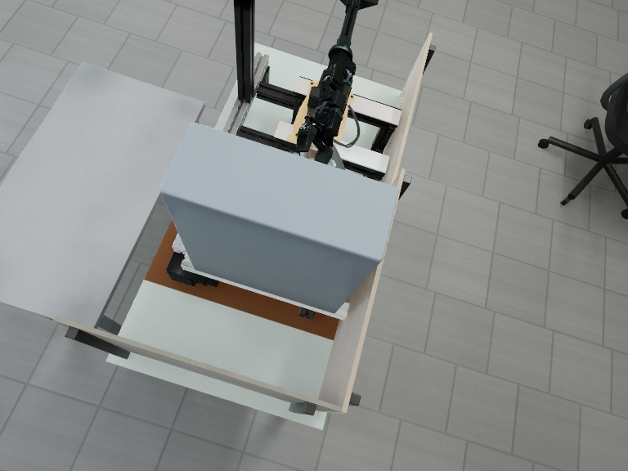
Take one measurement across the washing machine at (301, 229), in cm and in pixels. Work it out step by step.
Actual size ≈ 37.5 cm
Endpoints: (161, 185), (383, 256)
Size in the image = sqrt((383 - 161)^2 + (256 - 185)^2) = 233 px
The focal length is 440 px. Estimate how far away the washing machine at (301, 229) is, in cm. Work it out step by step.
Distance = focal length * actual size / size in the image = 440 * 37.5 / 233 = 70.8 cm
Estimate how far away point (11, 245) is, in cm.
119.9
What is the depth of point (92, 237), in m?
1.237
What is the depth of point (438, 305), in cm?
211.5
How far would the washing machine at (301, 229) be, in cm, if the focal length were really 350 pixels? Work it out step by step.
Distance = focal length * actual size / size in the image = 350 * 37.5 / 233 = 56.3 cm
